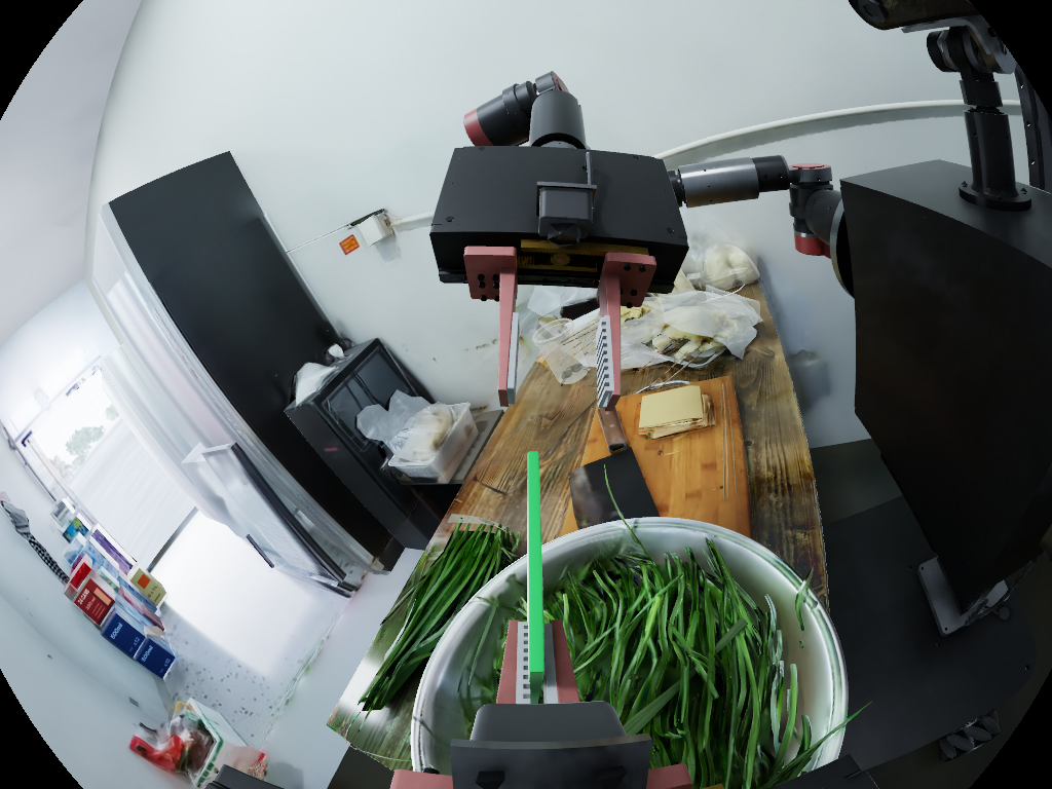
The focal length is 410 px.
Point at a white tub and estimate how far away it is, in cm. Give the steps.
Pixel: (461, 424)
Opposite edges: (410, 478), (474, 421)
Apparent size = √((474 - 410)² + (478 - 421)²) = 86 px
Actual size ≈ 31.7 cm
Distance from the camera = focal length × actual size / apparent size = 410 × 31.7 / 86 = 151.1 cm
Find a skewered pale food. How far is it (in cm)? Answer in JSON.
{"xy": [693, 340], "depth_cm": 75.1}
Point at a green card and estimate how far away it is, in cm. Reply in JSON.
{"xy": [534, 456], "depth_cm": 14.8}
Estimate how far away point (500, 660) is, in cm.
39.2
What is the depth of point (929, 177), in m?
0.20
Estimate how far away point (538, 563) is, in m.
0.11
